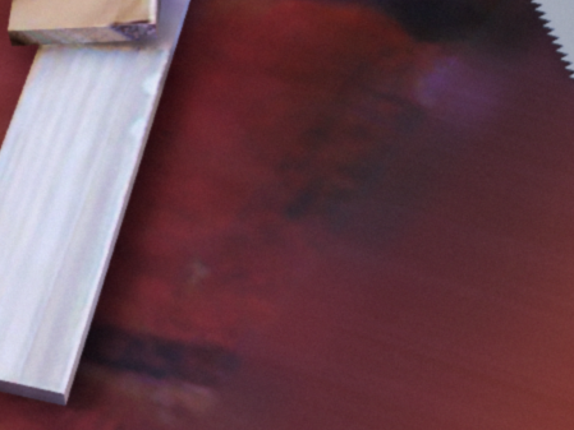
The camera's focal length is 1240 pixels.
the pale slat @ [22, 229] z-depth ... 370 mm.
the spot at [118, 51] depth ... 417 mm.
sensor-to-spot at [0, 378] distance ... 340 mm.
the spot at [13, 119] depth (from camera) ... 395 mm.
